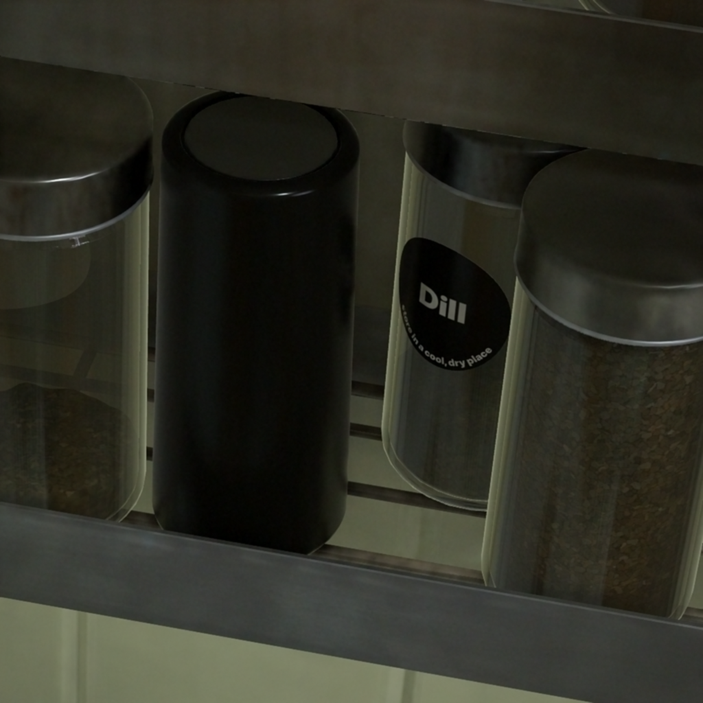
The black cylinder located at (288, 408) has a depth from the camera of 487 mm.
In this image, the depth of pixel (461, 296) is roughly 493 mm.
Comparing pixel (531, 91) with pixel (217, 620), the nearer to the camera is pixel (531, 91).
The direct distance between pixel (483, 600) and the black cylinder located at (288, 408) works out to 53 mm.
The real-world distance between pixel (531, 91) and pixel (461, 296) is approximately 83 mm.
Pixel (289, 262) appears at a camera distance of 466 mm.
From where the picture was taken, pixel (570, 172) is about 464 mm away.
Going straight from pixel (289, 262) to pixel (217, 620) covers 82 mm.
